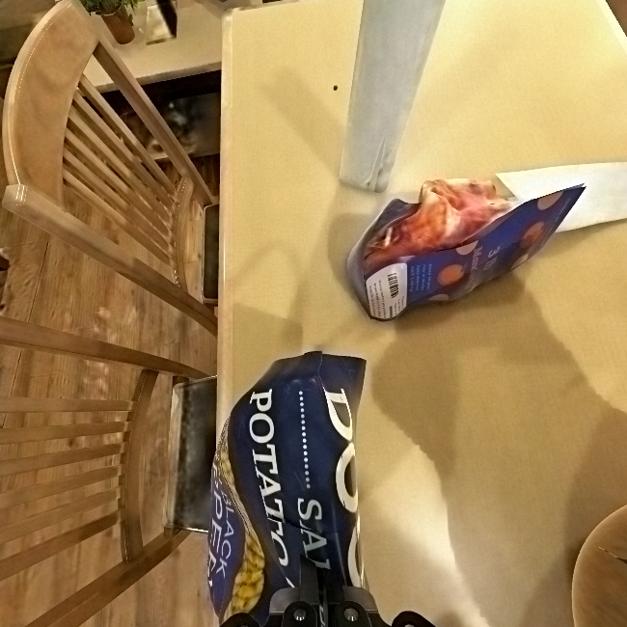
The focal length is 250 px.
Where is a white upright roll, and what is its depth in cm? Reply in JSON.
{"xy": [403, 31], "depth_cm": 23.6}
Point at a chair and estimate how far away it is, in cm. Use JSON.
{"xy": [35, 150], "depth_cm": 37.5}
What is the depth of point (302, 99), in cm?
46.7
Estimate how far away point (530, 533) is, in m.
0.28
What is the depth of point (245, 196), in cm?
42.3
